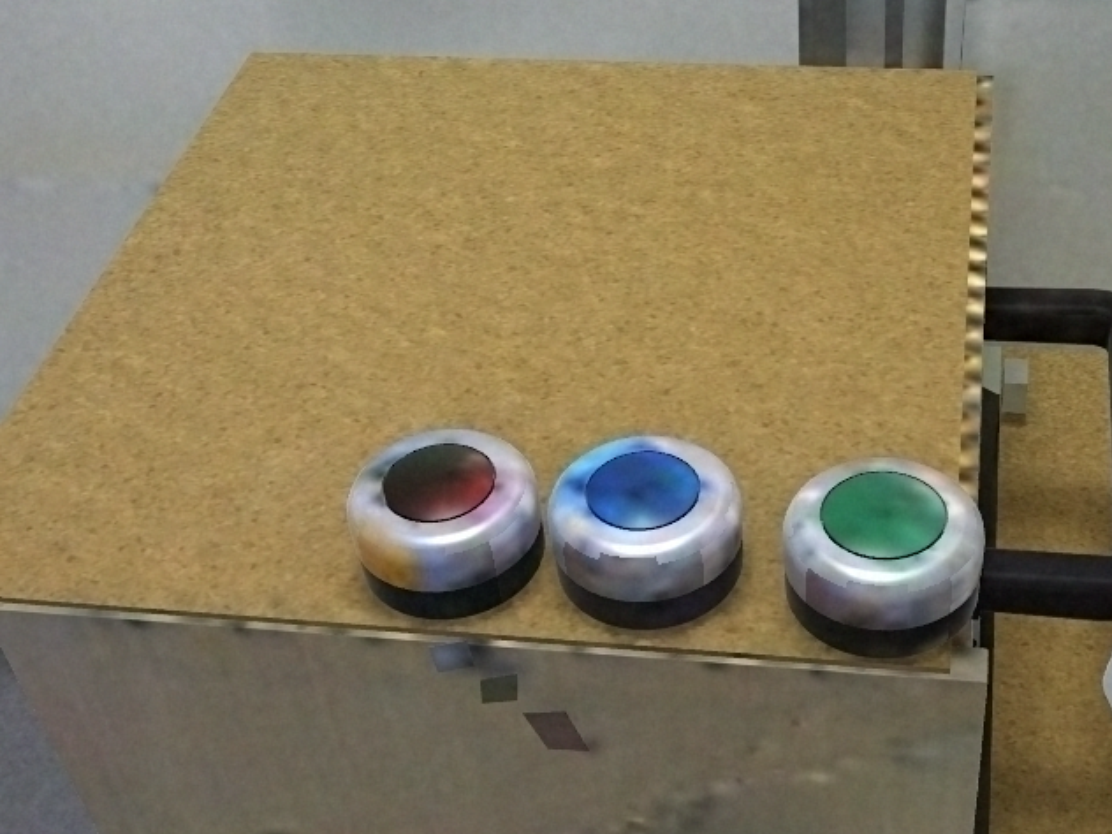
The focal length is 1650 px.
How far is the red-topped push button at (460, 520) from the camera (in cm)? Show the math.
Real size ≈ 6.9 cm
Opposite edges: (355, 547), (540, 501)
Size in pixels = sqrt((540 - 355)^2 + (547 - 501)^2) = 191 px
Depth = focal length * real size / size in pixels = 1650 * 6.9 / 191 = 59.6 cm
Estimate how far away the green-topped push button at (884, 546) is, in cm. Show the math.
Real size ≈ 7.4 cm
Opposite edges: (884, 457), (884, 658)
Size in pixels = 658 - 457 = 201 px
Depth = focal length * real size / size in pixels = 1650 * 7.4 / 201 = 60.7 cm
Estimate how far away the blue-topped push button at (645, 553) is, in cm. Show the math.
Real size ≈ 7.4 cm
Opposite edges: (642, 436), (648, 629)
Size in pixels = sqrt((648 - 642)^2 + (629 - 436)^2) = 193 px
Depth = focal length * real size / size in pixels = 1650 * 7.4 / 193 = 63.3 cm
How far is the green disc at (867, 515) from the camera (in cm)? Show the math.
Real size ≈ 4.3 cm
Opposite edges: (822, 515), (944, 515)
Size in pixels = 944 - 822 = 122 px
Depth = focal length * real size / size in pixels = 1650 * 4.3 / 122 = 58.2 cm
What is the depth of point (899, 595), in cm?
55.9
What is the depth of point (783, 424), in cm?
67.7
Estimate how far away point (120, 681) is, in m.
0.655
